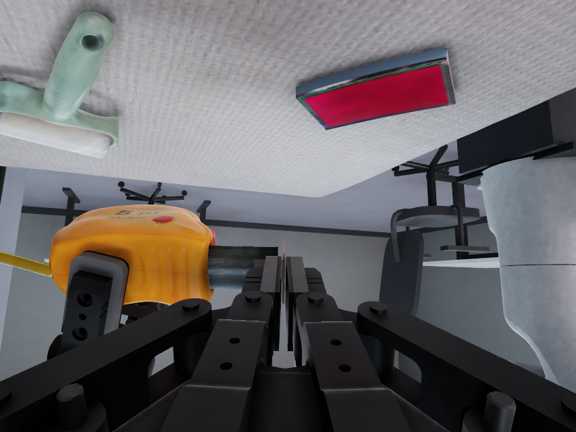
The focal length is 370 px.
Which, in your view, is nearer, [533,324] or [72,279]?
[72,279]

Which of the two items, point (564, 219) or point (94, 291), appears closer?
point (94, 291)

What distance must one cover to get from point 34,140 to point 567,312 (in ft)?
2.040

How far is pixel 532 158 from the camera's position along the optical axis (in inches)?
19.32

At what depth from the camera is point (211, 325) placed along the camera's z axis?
0.354 feet

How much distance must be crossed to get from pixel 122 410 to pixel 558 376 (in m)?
0.525

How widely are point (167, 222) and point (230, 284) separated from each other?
0.041m

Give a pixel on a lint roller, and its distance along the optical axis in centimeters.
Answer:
[40, 117], 31.1 centimeters

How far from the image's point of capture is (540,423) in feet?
0.237

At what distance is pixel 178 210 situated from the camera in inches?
7.76

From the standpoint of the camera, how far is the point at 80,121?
0.328m

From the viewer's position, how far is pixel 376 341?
0.344ft

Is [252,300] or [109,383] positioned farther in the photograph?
[252,300]

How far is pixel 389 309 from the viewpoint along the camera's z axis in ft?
0.360

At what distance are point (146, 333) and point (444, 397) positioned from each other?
75 mm

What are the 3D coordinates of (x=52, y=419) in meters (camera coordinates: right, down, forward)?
(-0.048, 0.041, 0.074)

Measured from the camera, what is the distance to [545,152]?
477 mm

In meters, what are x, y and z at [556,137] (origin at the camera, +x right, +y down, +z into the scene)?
(0.329, -0.096, 0.463)
